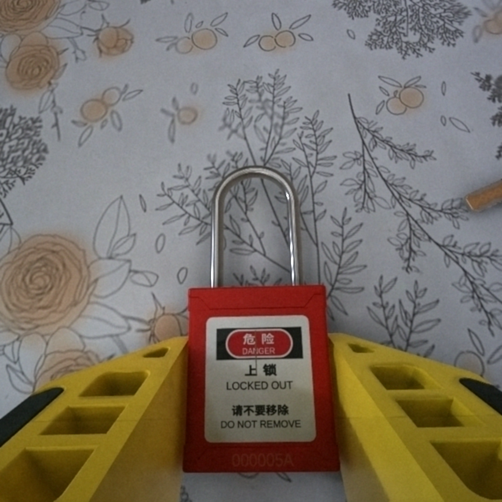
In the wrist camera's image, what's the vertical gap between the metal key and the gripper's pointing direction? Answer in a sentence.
Go 36mm up.
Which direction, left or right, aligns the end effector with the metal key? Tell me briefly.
The metal key? right.
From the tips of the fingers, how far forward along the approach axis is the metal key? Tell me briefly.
43mm along the approach axis.
